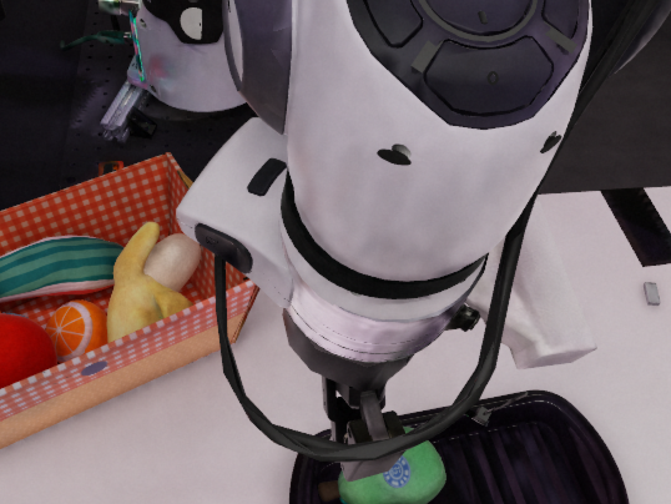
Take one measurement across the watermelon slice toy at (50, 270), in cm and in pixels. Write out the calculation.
Actual size ≈ 5.1 cm
Endpoints: (47, 237), (53, 295)
Size in the image = √((53 - 47)² + (295 - 237)²) = 58 px
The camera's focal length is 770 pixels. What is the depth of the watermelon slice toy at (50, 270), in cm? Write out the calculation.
Distance from the camera = focal length · actual size / size in the image = 770 · 5.1 / 58 = 67.7 cm
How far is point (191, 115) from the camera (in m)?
0.936
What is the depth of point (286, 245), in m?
0.304
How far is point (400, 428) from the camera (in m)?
0.403
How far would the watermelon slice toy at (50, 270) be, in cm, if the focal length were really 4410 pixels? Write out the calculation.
Distance from the camera = focal length · actual size / size in the image = 4410 · 5.1 / 58 = 387.8 cm
